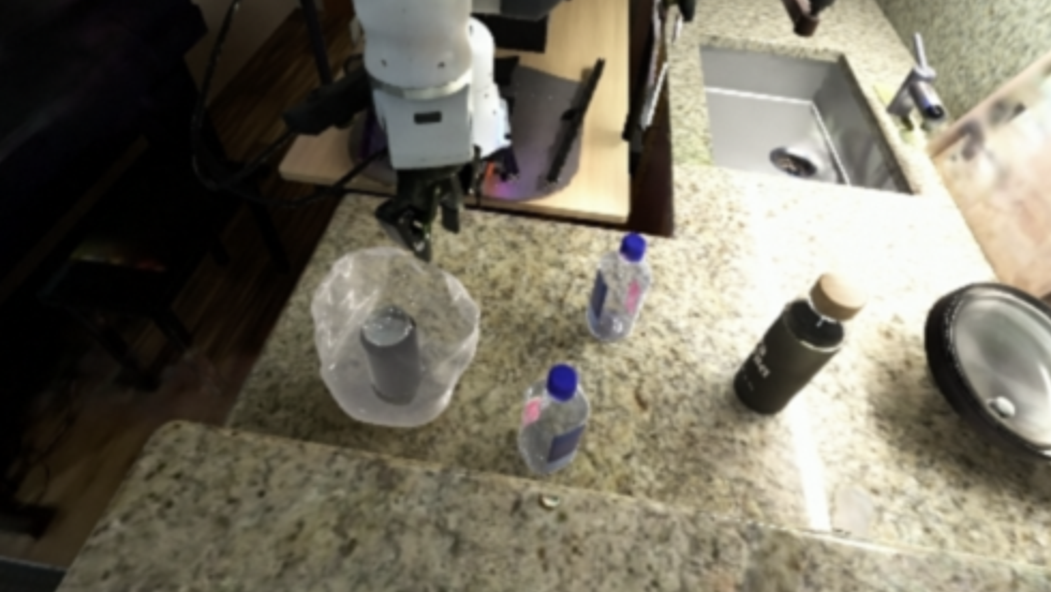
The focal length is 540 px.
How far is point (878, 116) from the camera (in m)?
1.21
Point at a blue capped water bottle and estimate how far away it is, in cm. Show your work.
Position in the image: (556, 447)
Edges: (521, 419), (581, 435)
Size in pixels = sqrt((581 - 521)**2 + (435 - 419)**2) = 62 px
Actual size ~ 6.6 cm
Distance from the camera = focal length * actual size / size in pixels = 540 * 6.6 / 62 = 57.5 cm
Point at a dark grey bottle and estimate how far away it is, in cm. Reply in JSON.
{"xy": [766, 380], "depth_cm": 66.6}
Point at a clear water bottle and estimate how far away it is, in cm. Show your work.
Position in the image: (625, 282)
Edges: (592, 289), (641, 305)
Size in pixels = sqrt((641 - 592)**2 + (305 - 289)**2) = 52 px
Actual size ~ 6.7 cm
Distance from the camera = focal length * actual size / size in pixels = 540 * 6.7 / 52 = 69.6 cm
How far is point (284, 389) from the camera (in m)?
0.70
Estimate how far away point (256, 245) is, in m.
2.05
